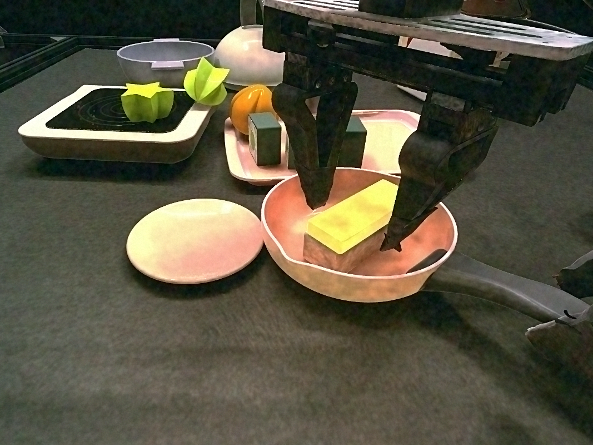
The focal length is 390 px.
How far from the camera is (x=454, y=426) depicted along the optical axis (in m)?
0.168

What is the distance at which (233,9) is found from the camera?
0.684 metres

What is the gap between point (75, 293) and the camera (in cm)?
21.6

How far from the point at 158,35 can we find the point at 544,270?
0.720 metres

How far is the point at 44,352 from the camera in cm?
18.4

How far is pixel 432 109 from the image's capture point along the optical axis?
163 mm

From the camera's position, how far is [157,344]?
0.629 feet

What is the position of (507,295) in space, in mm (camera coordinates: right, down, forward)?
(99, 34, 188)

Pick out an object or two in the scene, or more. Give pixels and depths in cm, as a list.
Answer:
- plate (210, 253): 24.4 cm
- green star shaped toy (153, 108): 31.7 cm

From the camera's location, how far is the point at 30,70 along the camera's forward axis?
21.83 inches

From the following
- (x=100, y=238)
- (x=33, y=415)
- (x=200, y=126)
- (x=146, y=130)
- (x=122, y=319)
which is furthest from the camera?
(x=200, y=126)

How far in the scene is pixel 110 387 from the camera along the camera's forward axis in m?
0.172

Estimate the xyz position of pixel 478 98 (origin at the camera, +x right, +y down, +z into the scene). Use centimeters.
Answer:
(6.9, -4.7, 15.0)

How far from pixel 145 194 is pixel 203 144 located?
0.102m

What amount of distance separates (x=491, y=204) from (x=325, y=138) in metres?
0.158

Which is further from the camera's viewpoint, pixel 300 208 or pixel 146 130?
pixel 146 130

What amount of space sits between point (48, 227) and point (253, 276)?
153mm

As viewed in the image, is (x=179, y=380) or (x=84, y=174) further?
(x=84, y=174)
